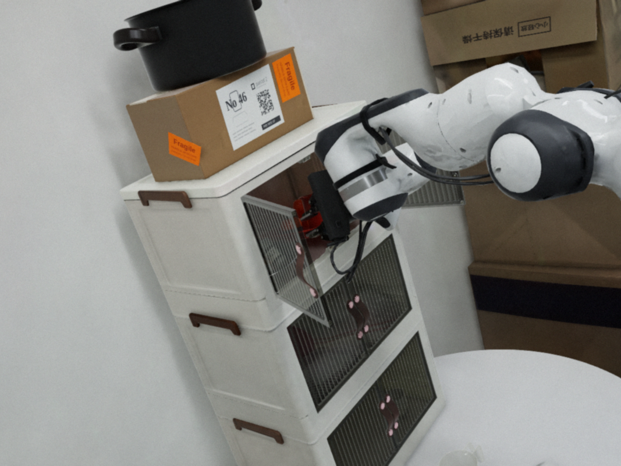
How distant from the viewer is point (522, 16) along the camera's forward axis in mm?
1750

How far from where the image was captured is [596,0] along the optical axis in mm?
1633

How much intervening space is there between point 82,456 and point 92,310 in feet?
0.959

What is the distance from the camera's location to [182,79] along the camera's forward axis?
111.8 cm

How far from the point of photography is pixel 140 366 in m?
1.349

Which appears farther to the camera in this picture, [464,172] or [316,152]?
[464,172]

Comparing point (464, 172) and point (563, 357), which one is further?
point (464, 172)

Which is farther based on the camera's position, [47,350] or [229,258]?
[47,350]

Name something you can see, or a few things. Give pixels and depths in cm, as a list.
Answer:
- black cooking pot (174, 33): 108.7 cm
- cardboard box (177, 145): 111.5 cm

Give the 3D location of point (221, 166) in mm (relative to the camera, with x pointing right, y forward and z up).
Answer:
(-161, 1139, 120)

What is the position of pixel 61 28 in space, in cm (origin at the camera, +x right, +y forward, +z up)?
(-47.0, 119.7, 38.6)

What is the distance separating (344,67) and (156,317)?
34.40 inches

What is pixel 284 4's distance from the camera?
159.7cm

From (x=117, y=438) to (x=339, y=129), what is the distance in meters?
0.801

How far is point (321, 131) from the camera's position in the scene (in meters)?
1.066

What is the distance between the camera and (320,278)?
1243 mm

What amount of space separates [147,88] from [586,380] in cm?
125.3

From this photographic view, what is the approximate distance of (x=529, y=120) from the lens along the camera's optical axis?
2.245 ft
